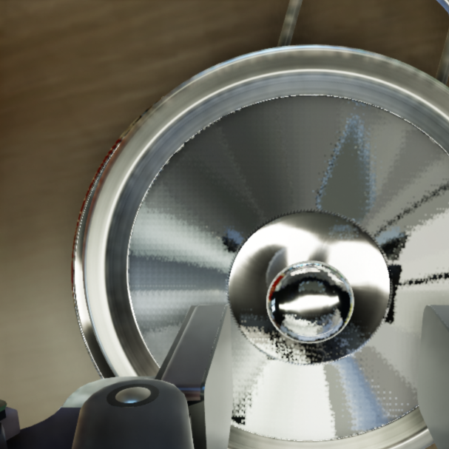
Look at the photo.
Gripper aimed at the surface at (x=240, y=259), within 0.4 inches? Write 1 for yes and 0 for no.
0
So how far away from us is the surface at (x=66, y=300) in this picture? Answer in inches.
6.2
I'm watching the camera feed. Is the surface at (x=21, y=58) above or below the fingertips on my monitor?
above
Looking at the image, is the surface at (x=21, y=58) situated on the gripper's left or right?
left
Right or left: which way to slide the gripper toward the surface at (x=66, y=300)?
left
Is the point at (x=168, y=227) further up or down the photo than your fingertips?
up
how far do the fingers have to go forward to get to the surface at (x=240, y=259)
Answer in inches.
0.5
